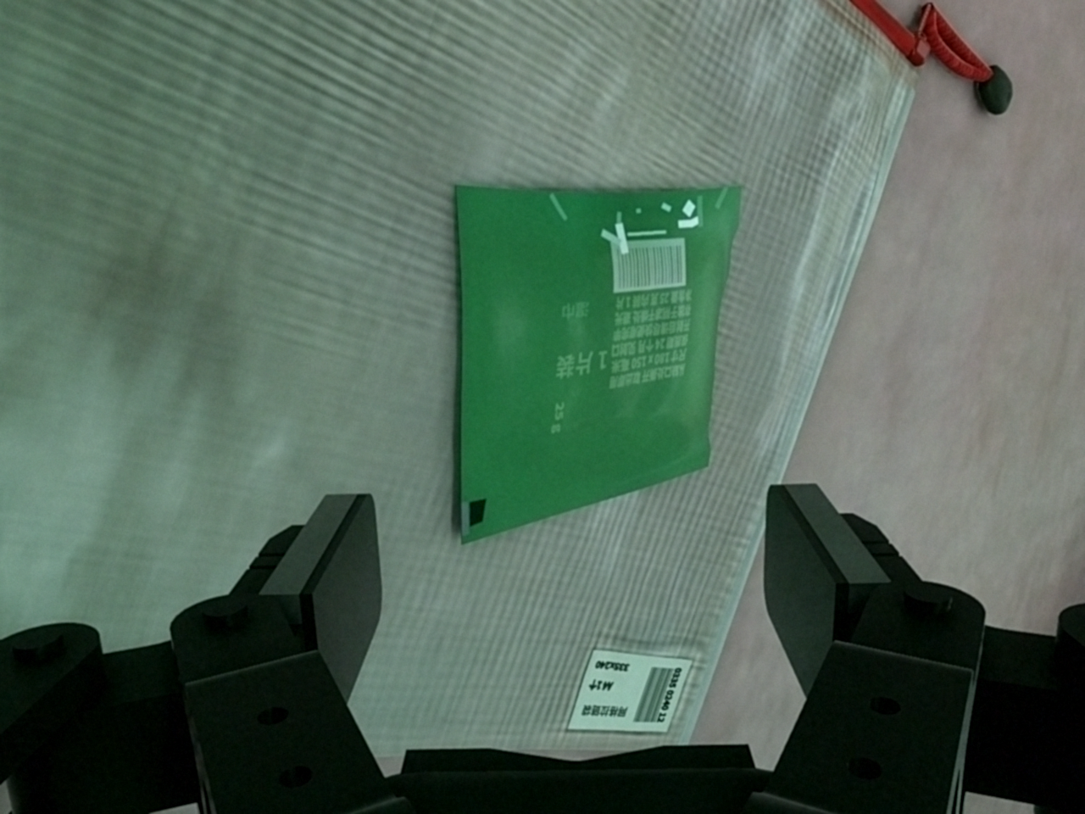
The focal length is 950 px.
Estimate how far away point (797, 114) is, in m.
0.272
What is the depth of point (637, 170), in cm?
24.6
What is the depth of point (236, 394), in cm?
19.4
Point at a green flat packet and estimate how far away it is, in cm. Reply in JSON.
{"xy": [542, 351], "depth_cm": 23.1}
